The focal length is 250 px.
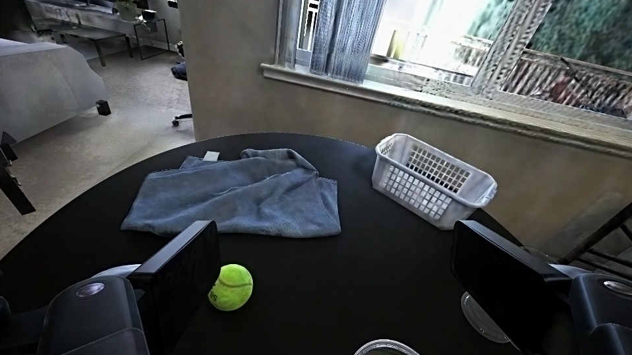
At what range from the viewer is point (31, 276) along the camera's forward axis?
1.259 ft

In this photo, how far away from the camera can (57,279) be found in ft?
1.268

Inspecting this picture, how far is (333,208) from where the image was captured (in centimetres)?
61.2

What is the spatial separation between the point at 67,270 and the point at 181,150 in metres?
0.375

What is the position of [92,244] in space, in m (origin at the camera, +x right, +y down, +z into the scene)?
(-0.389, 0.117, 0.440)

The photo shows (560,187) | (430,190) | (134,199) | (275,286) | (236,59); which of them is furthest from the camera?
(560,187)

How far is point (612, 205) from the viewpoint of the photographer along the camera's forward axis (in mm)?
1280

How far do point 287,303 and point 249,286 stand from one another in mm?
78

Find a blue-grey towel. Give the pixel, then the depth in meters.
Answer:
[298,201], 0.596 meters

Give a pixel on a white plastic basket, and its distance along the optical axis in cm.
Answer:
(446, 210), 59.8 cm

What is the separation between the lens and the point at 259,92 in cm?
113.5

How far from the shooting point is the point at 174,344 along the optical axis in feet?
0.206

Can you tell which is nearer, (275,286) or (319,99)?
(275,286)

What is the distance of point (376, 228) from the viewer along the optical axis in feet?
1.946

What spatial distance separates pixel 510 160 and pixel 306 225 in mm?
1157

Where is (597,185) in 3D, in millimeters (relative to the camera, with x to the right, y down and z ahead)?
(1361, 38, 1222)

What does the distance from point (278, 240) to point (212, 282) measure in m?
0.442

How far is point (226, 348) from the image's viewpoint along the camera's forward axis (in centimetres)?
35.5

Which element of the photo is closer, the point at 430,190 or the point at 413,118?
the point at 430,190
